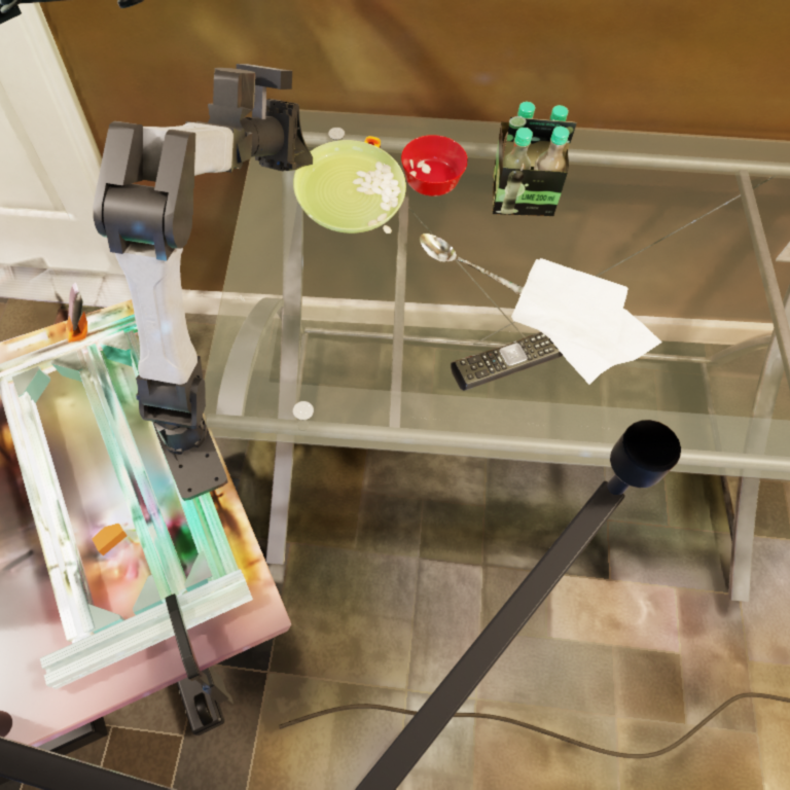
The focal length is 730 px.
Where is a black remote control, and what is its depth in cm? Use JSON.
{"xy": [540, 343], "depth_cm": 115.1}
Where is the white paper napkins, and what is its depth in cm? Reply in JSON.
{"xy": [581, 297], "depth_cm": 122.4}
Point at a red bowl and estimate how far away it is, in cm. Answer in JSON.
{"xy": [436, 151], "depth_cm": 135.9}
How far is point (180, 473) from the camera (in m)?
1.050
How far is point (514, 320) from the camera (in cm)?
117.1
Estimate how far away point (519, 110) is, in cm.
120.6
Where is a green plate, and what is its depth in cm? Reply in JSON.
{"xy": [337, 201], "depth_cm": 121.5}
